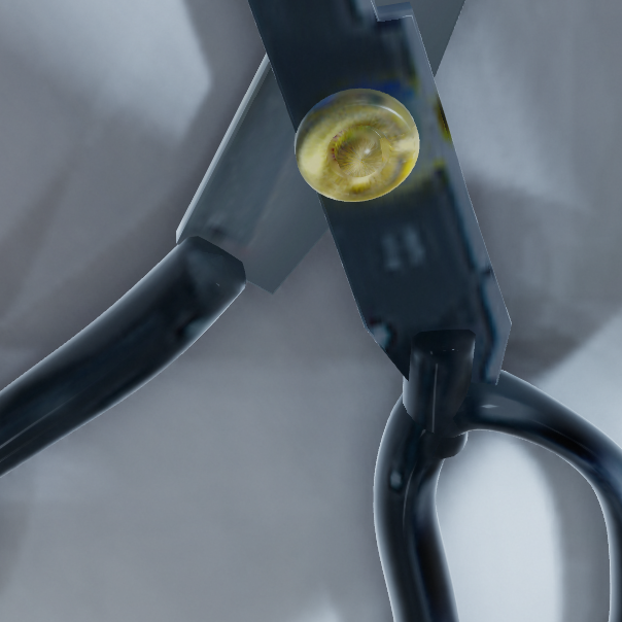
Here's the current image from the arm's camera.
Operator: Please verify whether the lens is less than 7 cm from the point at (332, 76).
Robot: nope
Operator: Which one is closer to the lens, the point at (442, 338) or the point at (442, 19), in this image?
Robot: the point at (442, 19)
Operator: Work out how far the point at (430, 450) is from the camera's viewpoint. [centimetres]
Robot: 15.7 cm
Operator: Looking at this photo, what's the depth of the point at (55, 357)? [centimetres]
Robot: 14.9 cm
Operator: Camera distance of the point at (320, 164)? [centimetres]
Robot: 12.9 cm
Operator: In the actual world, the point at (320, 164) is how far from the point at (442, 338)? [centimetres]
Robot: 3.1 cm
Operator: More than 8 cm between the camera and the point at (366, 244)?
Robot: yep
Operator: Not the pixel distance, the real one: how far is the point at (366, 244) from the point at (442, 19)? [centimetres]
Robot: 2.8 cm
